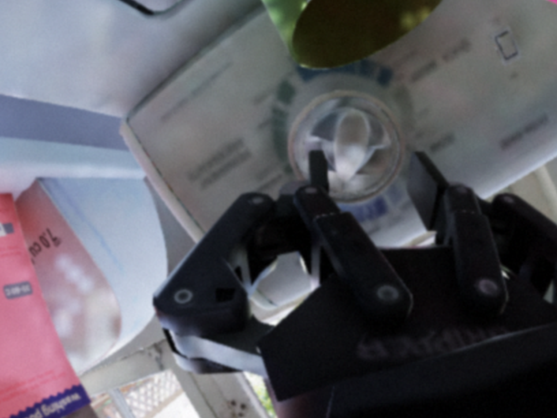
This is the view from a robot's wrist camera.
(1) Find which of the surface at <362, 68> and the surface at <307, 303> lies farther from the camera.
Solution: The surface at <362, 68>
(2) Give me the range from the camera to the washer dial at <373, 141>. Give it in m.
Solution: 0.186 m
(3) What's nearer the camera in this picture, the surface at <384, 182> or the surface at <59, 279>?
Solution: The surface at <384, 182>
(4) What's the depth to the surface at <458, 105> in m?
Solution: 0.190 m
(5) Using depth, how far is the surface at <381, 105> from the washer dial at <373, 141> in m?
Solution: 0.027 m
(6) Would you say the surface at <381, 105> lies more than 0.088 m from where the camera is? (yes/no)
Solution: Yes
